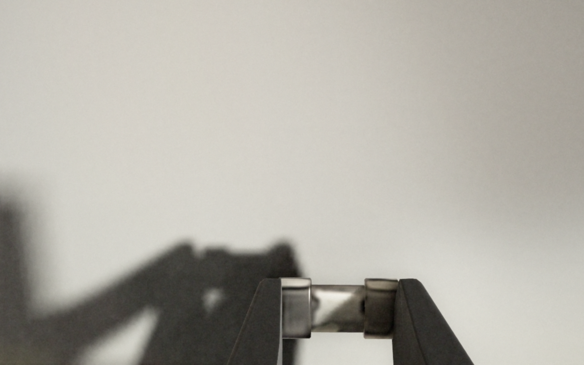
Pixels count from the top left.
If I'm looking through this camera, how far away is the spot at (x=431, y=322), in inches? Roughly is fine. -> Depth: 4 in.
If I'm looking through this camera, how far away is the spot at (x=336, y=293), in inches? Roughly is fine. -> Depth: 5 in.
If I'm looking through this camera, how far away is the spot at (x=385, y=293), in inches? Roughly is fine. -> Depth: 5 in.
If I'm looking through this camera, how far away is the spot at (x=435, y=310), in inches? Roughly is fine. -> Depth: 4 in.
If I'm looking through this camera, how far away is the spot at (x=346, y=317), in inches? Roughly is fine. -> Depth: 5 in.
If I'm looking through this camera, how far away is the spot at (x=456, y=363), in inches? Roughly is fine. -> Depth: 4 in.
